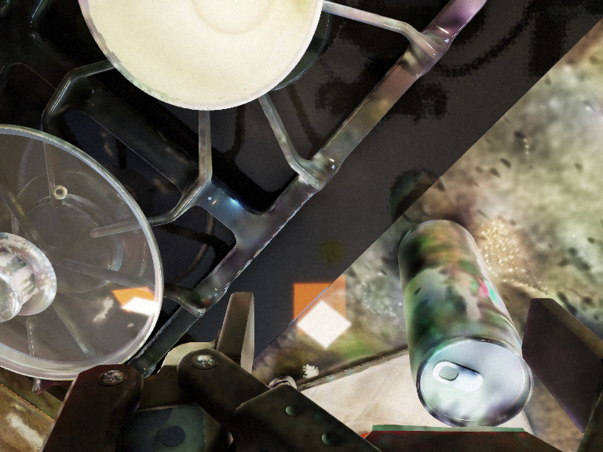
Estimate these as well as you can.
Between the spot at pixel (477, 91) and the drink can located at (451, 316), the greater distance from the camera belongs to the spot at pixel (477, 91).
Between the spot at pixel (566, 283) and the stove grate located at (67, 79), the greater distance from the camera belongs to the spot at pixel (566, 283).
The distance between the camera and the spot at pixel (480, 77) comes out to 33.2 cm.
